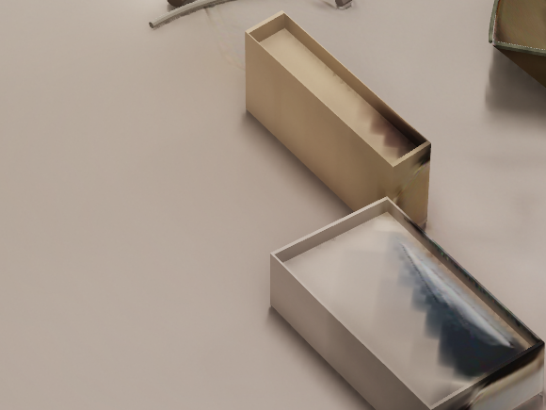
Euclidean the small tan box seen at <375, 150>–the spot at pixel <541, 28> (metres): 0.19
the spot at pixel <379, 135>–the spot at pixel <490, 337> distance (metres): 0.15
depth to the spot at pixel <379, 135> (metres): 1.35
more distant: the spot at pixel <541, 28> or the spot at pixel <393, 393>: spot at pixel <541, 28>
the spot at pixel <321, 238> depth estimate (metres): 1.30
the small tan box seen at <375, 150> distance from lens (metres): 1.32
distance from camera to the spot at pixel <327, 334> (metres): 1.26
